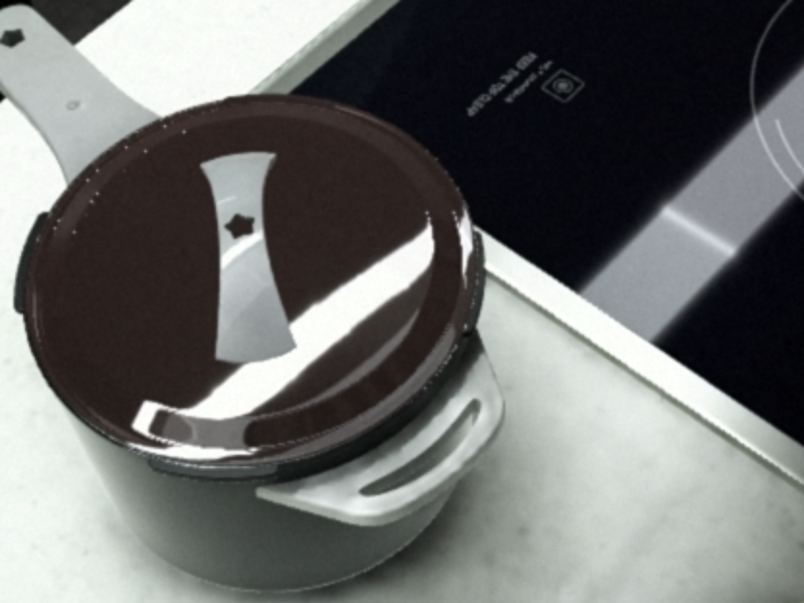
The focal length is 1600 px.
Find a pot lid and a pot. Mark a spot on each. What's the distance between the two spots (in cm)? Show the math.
Pot lid: pixel (272, 332), depth ≈ 37.6 cm
Pot: pixel (249, 542), depth ≈ 40.3 cm
Difference in the image plane ≈ 5.3 cm
Depth difference = 40.3 − 37.6 = 2.7 cm
Total distance = √(difference in the image plane² + depth difference²) = √(5.3² + 2.7²) = 5.9 cm
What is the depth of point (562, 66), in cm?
52.9
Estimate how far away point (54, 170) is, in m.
0.53
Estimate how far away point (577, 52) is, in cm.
53.2
